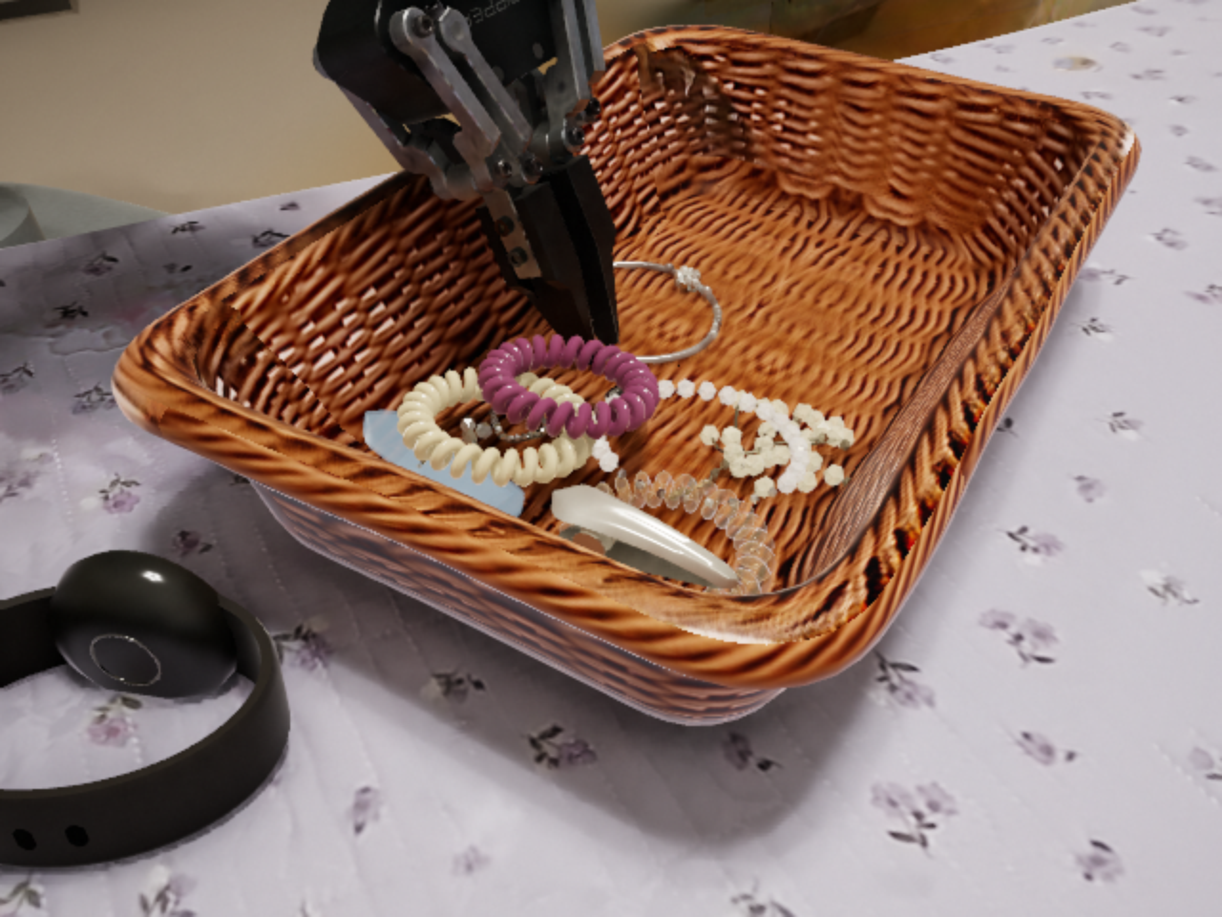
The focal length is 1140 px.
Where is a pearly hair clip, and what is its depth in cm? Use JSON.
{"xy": [629, 524], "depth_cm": 27.4}
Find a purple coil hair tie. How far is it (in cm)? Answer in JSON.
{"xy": [503, 363], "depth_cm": 31.7}
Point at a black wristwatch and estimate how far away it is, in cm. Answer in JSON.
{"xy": [126, 621], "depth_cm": 25.1}
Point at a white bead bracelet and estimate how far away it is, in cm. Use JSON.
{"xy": [781, 421], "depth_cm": 32.0}
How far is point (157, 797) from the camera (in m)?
0.225
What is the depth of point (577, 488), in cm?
28.3
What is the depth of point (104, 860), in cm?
23.0
